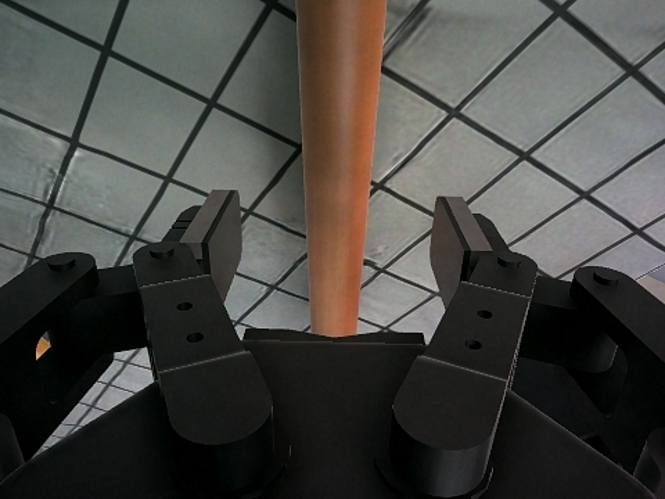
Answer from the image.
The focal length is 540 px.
**Question:** Estimate the distance that separates the spot at (130, 69) and the reddish-brown rod at (333, 92). (Unit: millimetres)
**Answer:** 77

**Question:** In this picture, how far from the camera is the reddish-brown rod at (333, 92), in millimetres?
**Answer:** 163

**Question:** How far is the spot at (625, 456) from where the picture was taken, in millimetres?
**Answer:** 96

**Question:** Estimate how far from the lens the spot at (191, 419) is. (Unit: millimetres)
**Answer:** 62

